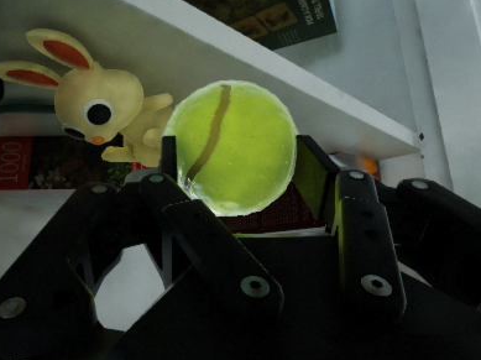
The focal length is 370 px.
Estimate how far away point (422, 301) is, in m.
0.082
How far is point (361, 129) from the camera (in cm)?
35.8
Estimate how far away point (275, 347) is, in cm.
7.0
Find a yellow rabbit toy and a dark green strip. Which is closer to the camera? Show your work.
Yellow rabbit toy: at (125, 110), depth: about 22.6 cm
Dark green strip: at (38, 110), depth: about 29.2 cm
Comparison: 22.6 < 29.2
Closer to the camera: yellow rabbit toy
